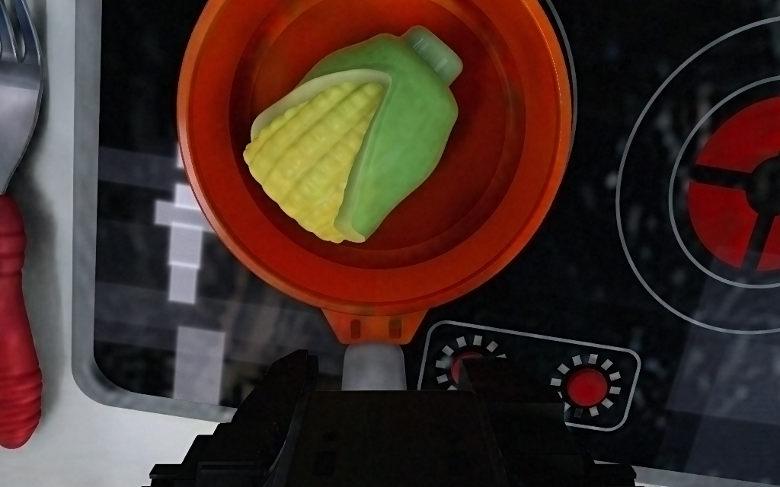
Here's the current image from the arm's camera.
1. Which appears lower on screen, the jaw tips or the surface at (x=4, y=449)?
the surface at (x=4, y=449)
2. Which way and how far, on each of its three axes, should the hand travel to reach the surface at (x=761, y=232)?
right by 109 millimetres; up by 38 millimetres; forward by 21 millimetres
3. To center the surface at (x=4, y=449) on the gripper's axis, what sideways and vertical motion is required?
left by 128 millimetres; down by 37 millimetres
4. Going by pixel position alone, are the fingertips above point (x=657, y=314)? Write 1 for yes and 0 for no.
0
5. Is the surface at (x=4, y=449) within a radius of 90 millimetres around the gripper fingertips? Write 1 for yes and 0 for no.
0
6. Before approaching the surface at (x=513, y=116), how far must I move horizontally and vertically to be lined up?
right by 34 millimetres; up by 71 millimetres
